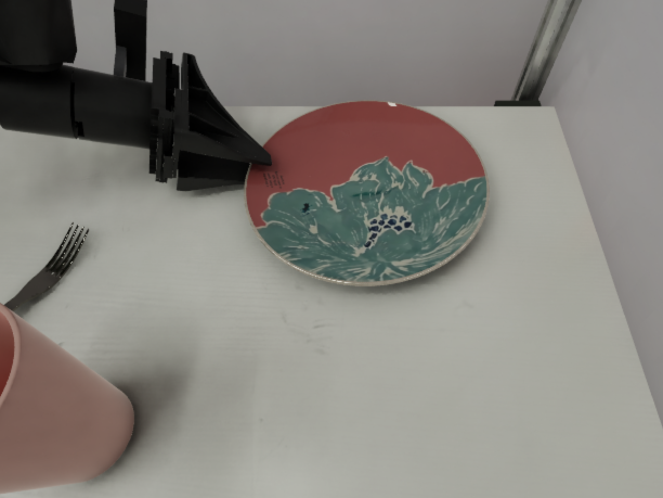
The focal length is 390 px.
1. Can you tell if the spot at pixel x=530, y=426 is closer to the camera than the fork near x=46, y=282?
Yes.
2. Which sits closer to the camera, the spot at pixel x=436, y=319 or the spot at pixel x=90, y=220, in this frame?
The spot at pixel x=436, y=319.
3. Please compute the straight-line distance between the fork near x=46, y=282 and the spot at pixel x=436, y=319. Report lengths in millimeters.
329 millimeters.
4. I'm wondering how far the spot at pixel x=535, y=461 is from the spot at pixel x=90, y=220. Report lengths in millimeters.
416 millimeters.
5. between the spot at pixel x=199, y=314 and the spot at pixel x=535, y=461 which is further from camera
The spot at pixel x=199, y=314.
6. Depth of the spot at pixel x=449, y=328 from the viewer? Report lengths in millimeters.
292 millimeters.
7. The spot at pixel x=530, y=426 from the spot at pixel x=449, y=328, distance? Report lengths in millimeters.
81 millimeters.
